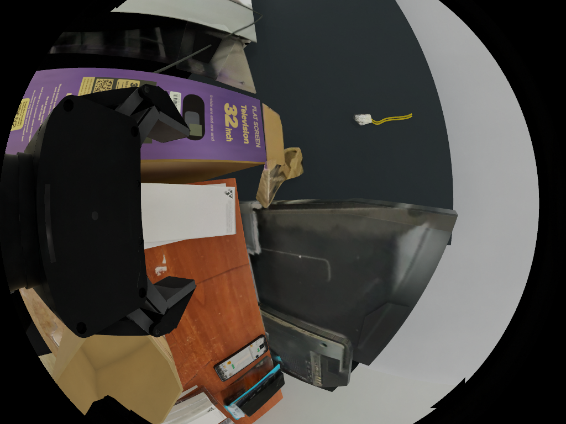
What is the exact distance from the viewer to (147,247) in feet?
0.78

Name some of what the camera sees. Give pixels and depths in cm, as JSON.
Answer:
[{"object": "black rectangular slab", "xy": [267, 393], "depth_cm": 35.7}, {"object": "opened phone chassis", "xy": [221, 371], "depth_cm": 33.1}, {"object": "white box", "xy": [192, 399], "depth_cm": 24.2}, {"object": "television", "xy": [342, 243], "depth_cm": 29.0}]

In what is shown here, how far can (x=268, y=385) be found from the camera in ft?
1.19

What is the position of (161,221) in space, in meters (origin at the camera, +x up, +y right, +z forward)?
(-0.013, -0.174, 0.242)

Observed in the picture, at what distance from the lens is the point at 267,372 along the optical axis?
0.38 metres

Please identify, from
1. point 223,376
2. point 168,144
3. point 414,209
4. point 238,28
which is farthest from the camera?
point 238,28

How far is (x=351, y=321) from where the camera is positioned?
0.30 m

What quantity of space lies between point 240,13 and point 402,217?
77.5 centimetres

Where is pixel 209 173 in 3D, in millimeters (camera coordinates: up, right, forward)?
(91, -171, 430)

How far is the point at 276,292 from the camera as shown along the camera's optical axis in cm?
42.2

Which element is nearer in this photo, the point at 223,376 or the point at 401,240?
the point at 401,240

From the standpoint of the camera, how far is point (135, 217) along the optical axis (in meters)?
0.06

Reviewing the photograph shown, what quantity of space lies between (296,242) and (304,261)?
39mm

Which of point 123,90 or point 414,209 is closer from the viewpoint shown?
point 123,90

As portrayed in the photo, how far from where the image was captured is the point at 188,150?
0.842 feet

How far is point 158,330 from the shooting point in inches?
3.18

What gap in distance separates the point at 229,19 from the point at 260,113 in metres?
0.42

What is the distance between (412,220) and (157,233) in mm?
342
